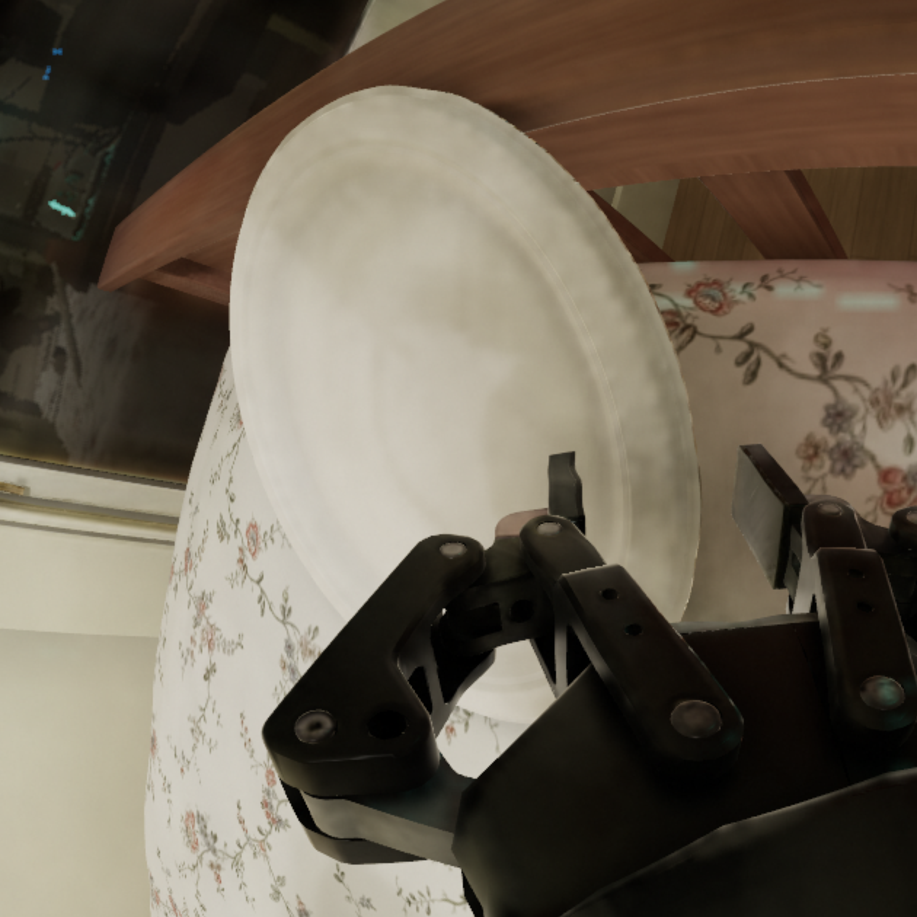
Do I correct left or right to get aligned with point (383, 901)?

left

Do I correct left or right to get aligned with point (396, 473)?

left

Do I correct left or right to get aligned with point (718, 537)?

right

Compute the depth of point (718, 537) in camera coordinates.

21.6 centimetres

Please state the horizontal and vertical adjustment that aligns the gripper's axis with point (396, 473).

8.8 centimetres to the left, 3.6 centimetres down

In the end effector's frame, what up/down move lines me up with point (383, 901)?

28.2 centimetres down

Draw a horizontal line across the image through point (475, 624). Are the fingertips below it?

no

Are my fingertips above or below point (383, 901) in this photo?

above

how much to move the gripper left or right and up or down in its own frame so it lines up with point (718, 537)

3.2 centimetres to the right, 3.7 centimetres down

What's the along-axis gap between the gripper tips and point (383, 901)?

2.6 centimetres

